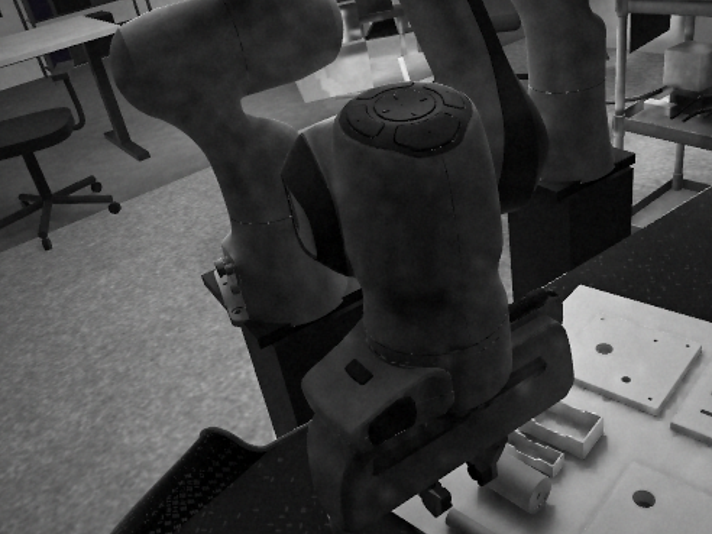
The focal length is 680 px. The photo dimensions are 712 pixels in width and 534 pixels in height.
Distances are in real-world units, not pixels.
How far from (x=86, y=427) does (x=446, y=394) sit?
1.86 meters

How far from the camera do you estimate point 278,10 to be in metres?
0.68

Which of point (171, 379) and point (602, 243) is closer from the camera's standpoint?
point (602, 243)

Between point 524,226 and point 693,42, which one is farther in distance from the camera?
point 693,42

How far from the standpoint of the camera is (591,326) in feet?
2.45

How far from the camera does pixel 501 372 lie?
40.4cm

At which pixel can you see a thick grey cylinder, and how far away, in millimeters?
[524,489], 559 millimeters

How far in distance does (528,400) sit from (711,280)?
0.45m

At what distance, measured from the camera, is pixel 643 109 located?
205.5 cm

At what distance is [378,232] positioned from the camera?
34.5 cm

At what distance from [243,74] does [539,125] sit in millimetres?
370

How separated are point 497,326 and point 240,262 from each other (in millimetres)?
499

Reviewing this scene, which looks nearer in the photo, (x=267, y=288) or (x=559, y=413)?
(x=559, y=413)

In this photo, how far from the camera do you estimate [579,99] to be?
0.98 metres

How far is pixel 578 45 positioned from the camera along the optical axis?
941mm

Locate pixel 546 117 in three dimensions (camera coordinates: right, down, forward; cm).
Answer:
(28.3, -22.2, 101.3)

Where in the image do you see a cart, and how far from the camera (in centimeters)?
(701,135), 178.9 centimeters

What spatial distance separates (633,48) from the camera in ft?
6.16

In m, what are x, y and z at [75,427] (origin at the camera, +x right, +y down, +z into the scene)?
(-0.826, 0.474, 2.003)
